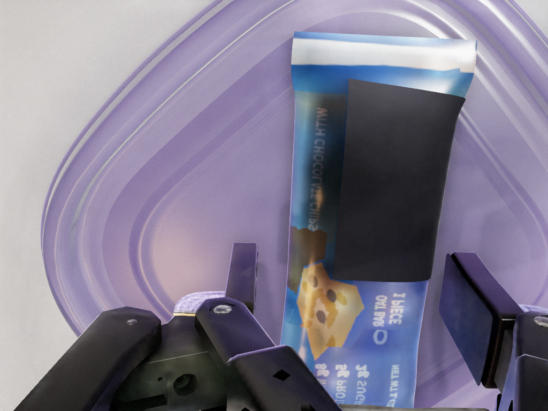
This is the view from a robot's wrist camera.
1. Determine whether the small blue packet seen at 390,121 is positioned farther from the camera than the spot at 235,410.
yep
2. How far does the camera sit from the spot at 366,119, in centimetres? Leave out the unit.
14.8
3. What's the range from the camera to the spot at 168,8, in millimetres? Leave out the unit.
153
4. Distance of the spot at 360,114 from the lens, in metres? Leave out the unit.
0.148
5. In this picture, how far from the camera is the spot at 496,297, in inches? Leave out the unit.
5.4
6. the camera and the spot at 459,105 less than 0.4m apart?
yep
